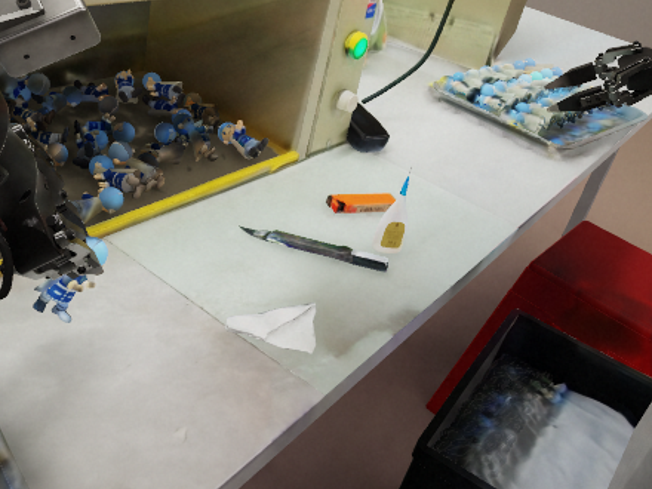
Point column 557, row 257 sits 147 cm from the camera.
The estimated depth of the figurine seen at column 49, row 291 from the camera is 49 cm.
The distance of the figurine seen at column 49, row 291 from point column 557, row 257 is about 119 cm.
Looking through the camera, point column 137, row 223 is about 66 cm away.
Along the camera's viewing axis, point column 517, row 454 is 103 cm out.
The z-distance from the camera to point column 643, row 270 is 148 cm.
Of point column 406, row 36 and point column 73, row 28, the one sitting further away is point column 406, row 36.
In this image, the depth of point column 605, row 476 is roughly 104 cm.
